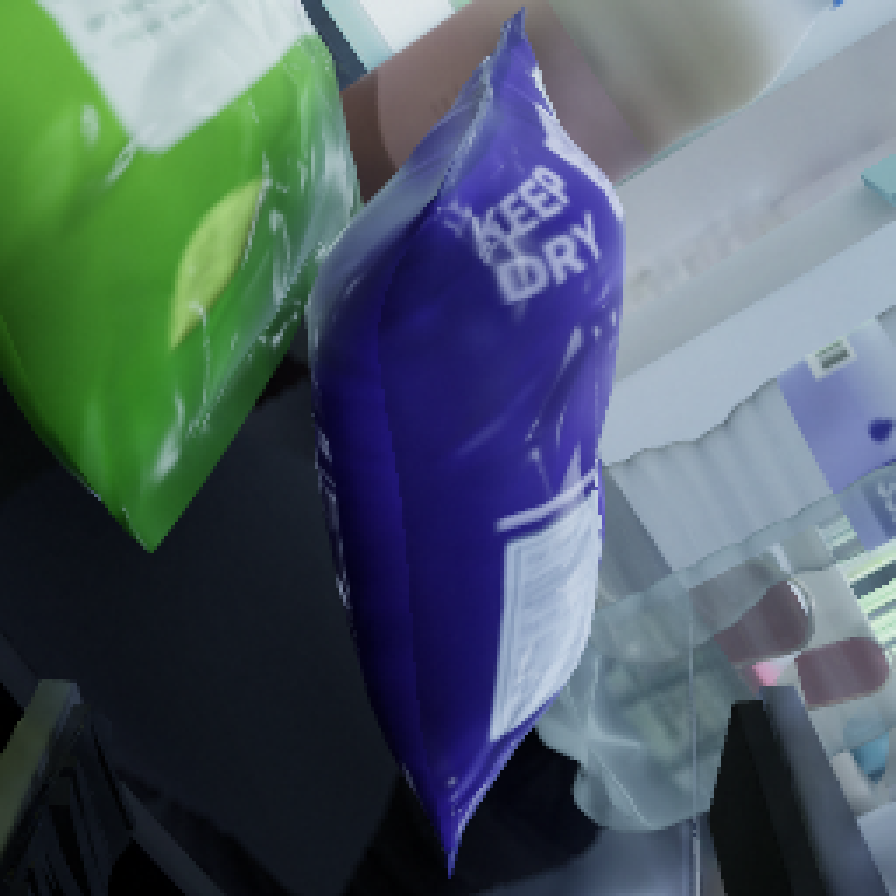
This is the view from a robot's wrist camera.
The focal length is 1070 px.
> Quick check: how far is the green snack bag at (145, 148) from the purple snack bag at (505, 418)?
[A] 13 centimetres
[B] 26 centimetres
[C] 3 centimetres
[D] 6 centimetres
D
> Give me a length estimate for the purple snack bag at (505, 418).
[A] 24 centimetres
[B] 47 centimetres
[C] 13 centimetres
C
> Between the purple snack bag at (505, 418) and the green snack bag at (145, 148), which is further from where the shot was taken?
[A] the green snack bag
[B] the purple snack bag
B
